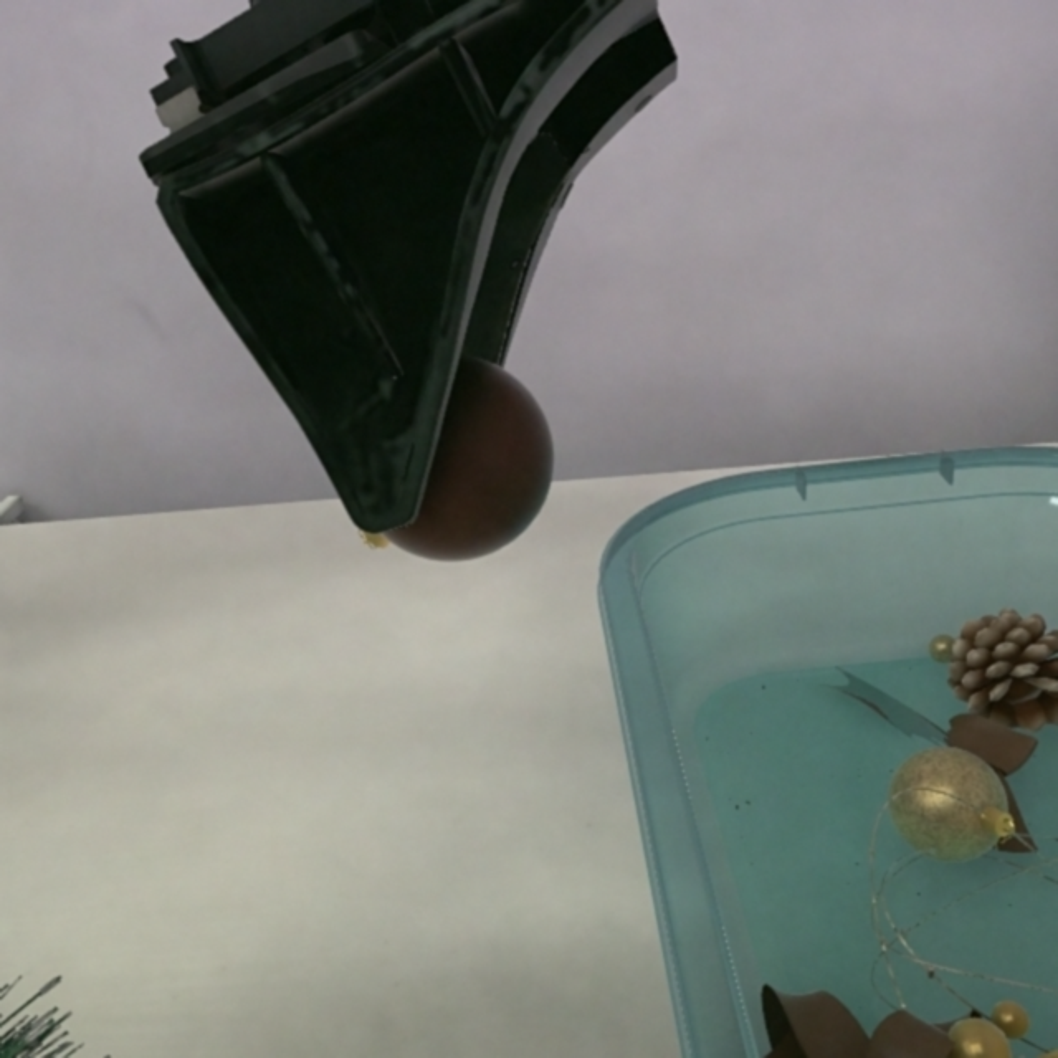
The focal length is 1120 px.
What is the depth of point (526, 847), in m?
0.420
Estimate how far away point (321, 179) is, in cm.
22.6
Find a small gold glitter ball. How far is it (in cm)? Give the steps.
Position in the image: (939, 767)
Edge pixels: (928, 749), (966, 861)
Size in the image = sqrt((966 - 928)**2 + (861 - 749)**2) = 118 px
Real size ~ 3.8 cm
Distance = focal length * real size / size in the image = 1120 * 3.8 / 118 = 36.1 cm
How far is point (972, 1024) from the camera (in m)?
0.288
